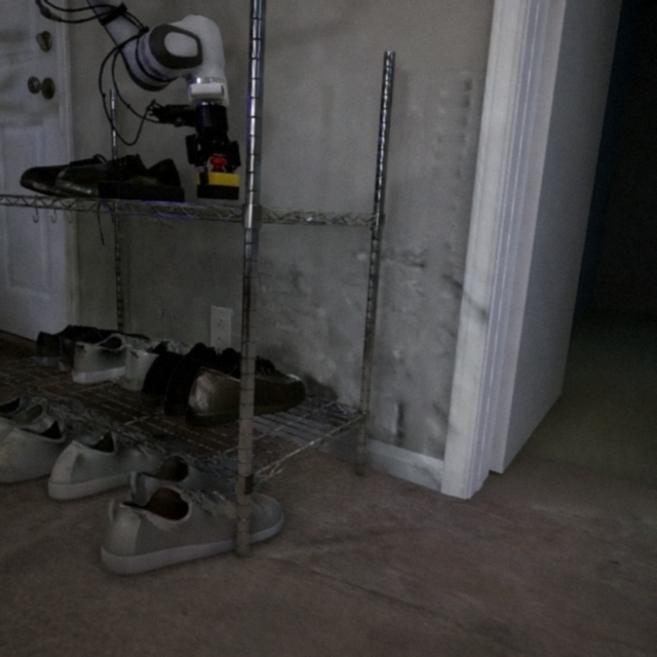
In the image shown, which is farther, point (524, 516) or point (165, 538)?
point (524, 516)

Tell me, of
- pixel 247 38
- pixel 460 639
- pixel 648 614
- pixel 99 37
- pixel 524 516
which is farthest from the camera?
pixel 99 37

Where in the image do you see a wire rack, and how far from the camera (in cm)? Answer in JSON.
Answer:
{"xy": [257, 23], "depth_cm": 72.5}

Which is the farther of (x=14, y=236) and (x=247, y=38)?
(x=14, y=236)

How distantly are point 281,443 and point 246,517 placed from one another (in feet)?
1.541

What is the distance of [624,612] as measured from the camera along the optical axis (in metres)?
0.826

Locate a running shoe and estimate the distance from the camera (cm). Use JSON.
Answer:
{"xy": [134, 540], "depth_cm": 83.9}

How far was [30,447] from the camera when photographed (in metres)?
1.101

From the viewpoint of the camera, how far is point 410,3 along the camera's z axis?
3.473 feet

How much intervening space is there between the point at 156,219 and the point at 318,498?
94.1cm

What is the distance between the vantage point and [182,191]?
1106 millimetres

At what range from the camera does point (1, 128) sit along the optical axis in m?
1.955

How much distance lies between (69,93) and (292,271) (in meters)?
1.007

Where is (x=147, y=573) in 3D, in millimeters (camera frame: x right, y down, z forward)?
(-290, 392, 851)

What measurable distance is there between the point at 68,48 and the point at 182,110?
2.502 ft

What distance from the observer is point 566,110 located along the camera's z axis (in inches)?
46.67

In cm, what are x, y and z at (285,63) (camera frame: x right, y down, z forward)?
(-9.9, -61.8, 123.8)

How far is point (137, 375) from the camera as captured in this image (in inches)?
48.44

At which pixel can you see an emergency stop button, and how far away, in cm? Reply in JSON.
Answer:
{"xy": [218, 177], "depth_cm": 117.2}

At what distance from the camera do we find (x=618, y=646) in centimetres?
75.7
